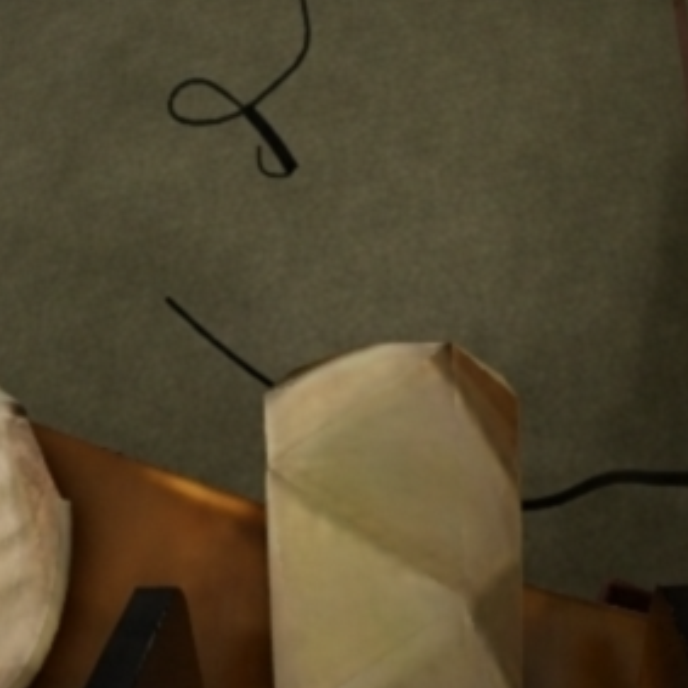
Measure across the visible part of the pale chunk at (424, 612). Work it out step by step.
Physical size: about 3.3 cm
Edge pixels: (270, 614), (522, 611)
Size in the image = sqrt((522 - 270)^2 + (614 - 611)^2) = 252 px
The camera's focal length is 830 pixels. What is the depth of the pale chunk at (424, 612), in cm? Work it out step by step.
Distance = focal length * physical size / size in the image = 830 * 3.3 / 252 = 10.9 cm
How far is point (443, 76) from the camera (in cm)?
113.4
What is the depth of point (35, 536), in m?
0.12
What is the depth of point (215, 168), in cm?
108.1
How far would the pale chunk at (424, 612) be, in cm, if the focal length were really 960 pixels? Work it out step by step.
Distance = focal length * physical size / size in the image = 960 * 3.3 / 252 = 12.6 cm
